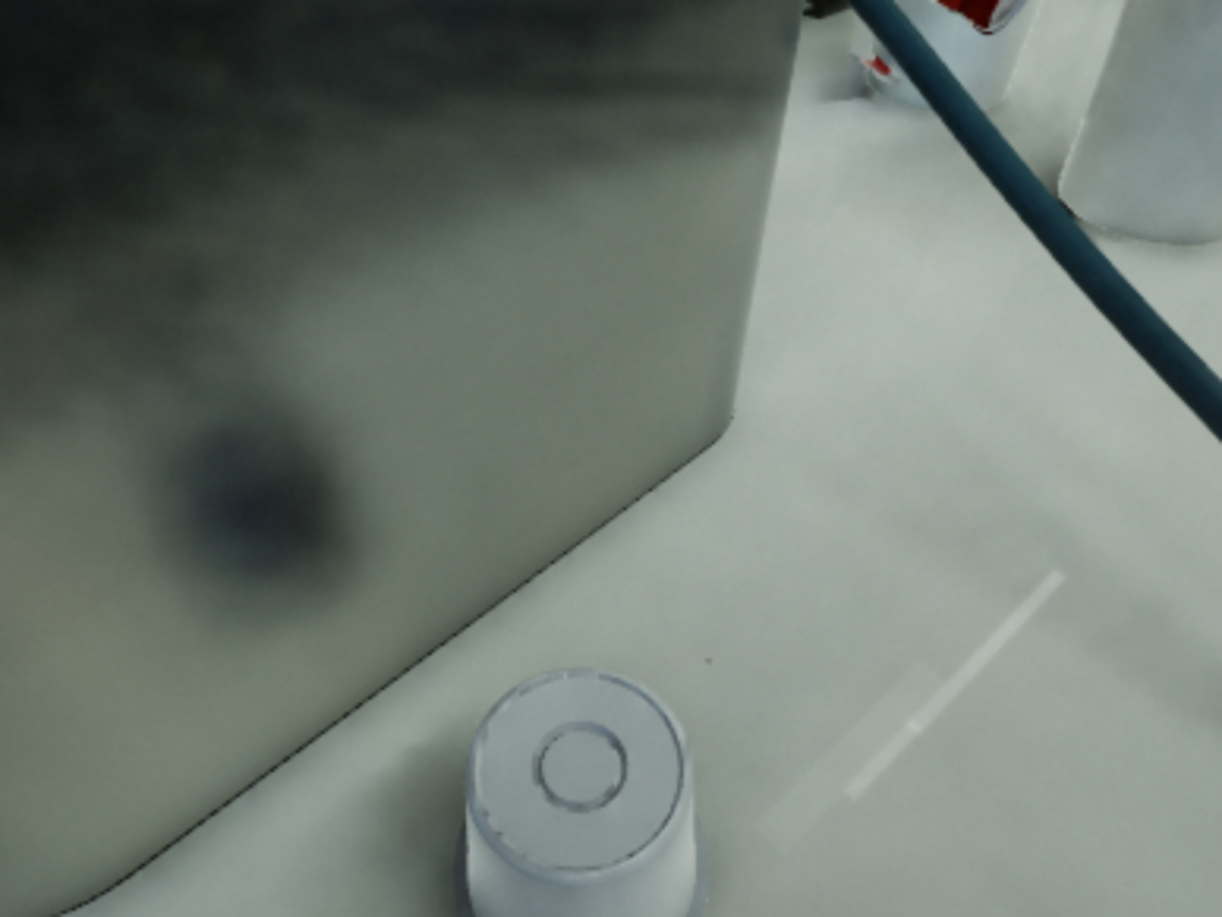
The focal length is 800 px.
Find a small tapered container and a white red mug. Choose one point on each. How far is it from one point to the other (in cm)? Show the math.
Small tapered container: pixel (565, 798), depth ≈ 12.6 cm
White red mug: pixel (1198, 111), depth ≈ 29.6 cm
Difference in the image plane ≈ 29.5 cm
Depth difference = 29.6 - 12.6 = 17.0 cm
Straight-line distance = sqrt(difference in the image plane^2 + depth difference^2) = sqrt(29.5^2 + 17.0^2) = 34.0 cm
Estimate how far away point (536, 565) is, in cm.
20.6
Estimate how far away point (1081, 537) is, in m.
0.222
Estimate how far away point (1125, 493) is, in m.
0.234
